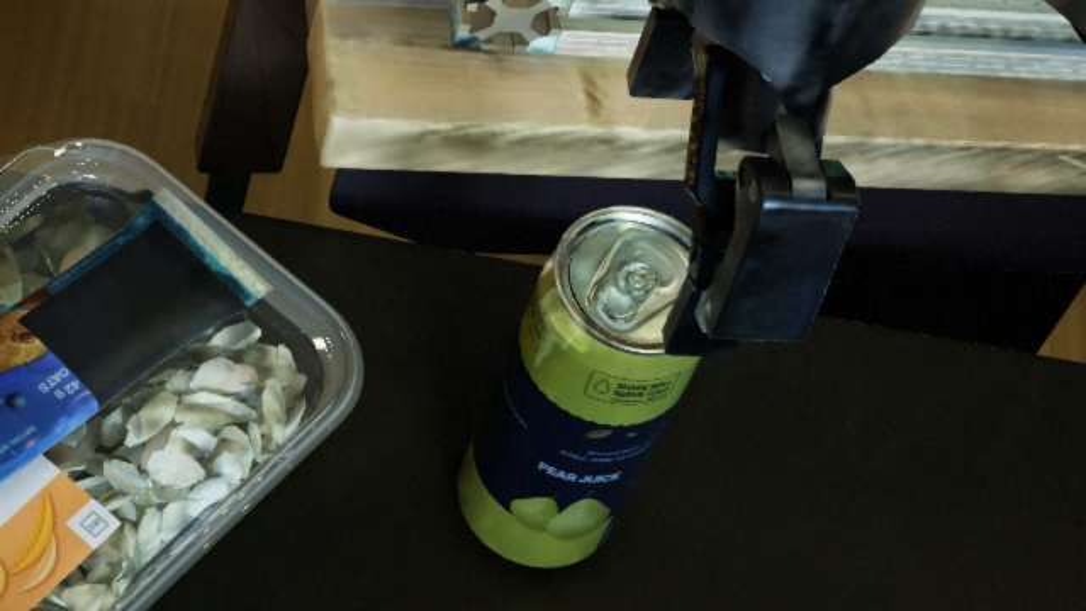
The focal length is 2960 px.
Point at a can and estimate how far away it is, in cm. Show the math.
Pixel: (545, 447)
Edges: (507, 353), (668, 421)
Size in the image = sqrt((668 - 507)^2 + (421 - 353)^2) = 175 px
True size: about 5.6 cm
Depth = focal length * true size / size in the image = 2960 * 5.6 / 175 = 94.7 cm
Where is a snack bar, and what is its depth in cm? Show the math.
Pixel: (72, 325)
Edges: (56, 276), (133, 382)
Size in the image = sqrt((133 - 56)^2 + (382 - 276)^2) = 131 px
True size: about 4.4 cm
Depth = focal length * true size / size in the image = 2960 * 4.4 / 131 = 99.4 cm
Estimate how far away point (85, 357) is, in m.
0.935
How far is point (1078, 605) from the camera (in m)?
1.067
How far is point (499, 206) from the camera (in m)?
1.122
